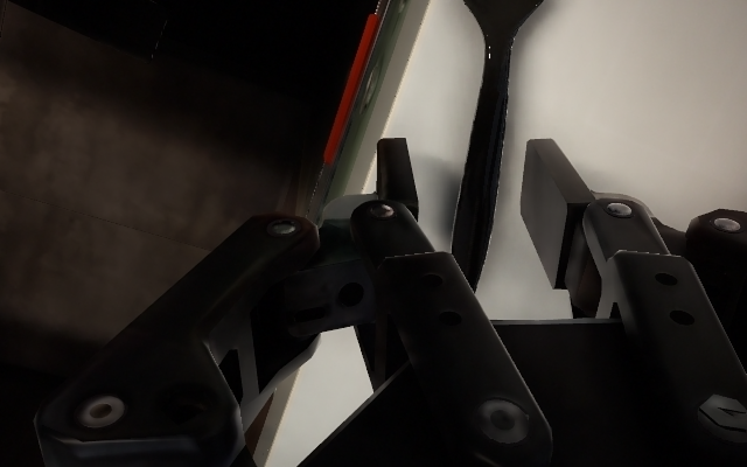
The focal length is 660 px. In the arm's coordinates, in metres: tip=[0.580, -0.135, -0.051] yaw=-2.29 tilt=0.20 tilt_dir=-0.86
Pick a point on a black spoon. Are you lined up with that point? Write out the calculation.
Black spoon: at (467, 225)
Where the gripper would land: (444, 156)
Gap right in the picture ≈ 0.005 m
Gap up in the picture ≈ -0.018 m
Picture right, in the arm's axes = (cos(yaw), sin(yaw)) = (cos(-2.29), sin(-2.29)) = (-0.659, -0.752)
Picture up, in the arm's axes = (-sin(yaw), cos(yaw)) = (0.752, -0.659)
Move = gap right × picture right + gap up × picture up = 0.005 × (-0.659, -0.752) + (-0.018) × (0.752, -0.659) = (-0.017, 0.008) m
Goal = tip + move = (0.580, -0.135) + (-0.017, 0.008) = (0.563, -0.127) m
Length of the move = √((-0.017)² + 0.008²) = 0.019 m
Lined up (within 0.02 m)? 0.019 < 0.02, so yes
